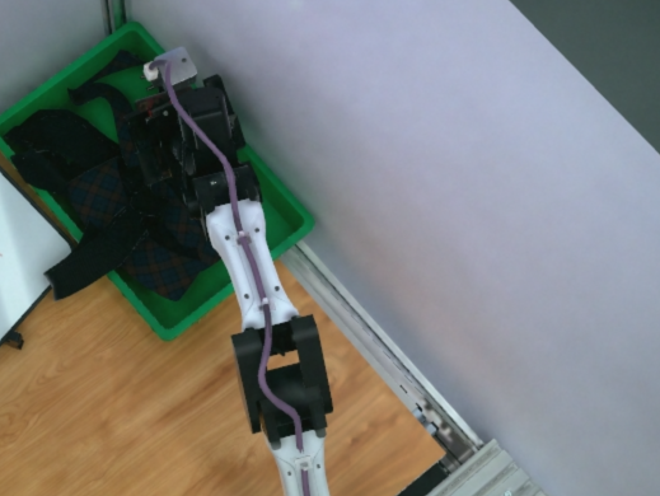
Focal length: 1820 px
- Do you think the point at (x=78, y=48) or the point at (x=492, y=219) is closer to the camera?
Options: the point at (x=492, y=219) | the point at (x=78, y=48)
- the point at (x=492, y=219)
- Of the point at (x=60, y=422) and the point at (x=497, y=248), is the latter farther from the camera?
Options: Yes | No
- No
- Ranking the point at (x=613, y=387) and the point at (x=183, y=408) by distance from the camera, which comes out farther?
Options: the point at (x=613, y=387) | the point at (x=183, y=408)
- the point at (x=183, y=408)
- does the point at (x=69, y=457) sit further than 3 feet away from the lens
Options: No | Yes
- Yes
